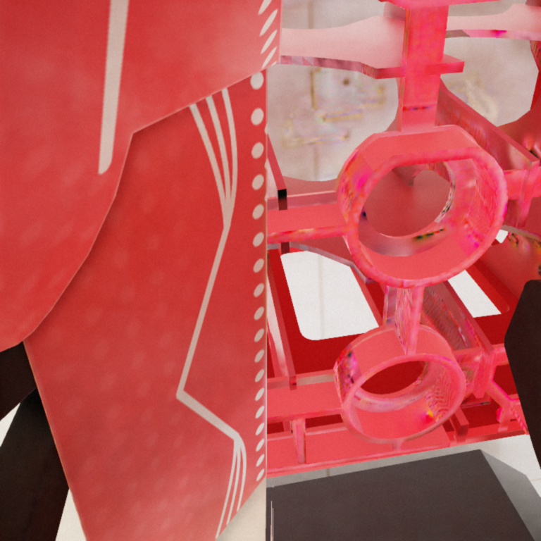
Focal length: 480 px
The lateral move that lines the hand up with the surface at (444, 315) is 6 cm to the right.
Ignoring sideways offset, the surface at (282, 352) is ahead of the fingertips along the approach axis by 6 cm.
The remaining forward travel before the fingers are even with the surface at (444, 315) is 9 cm.
The separation between the fingertips and the surface at (262, 370) measures 4 cm.
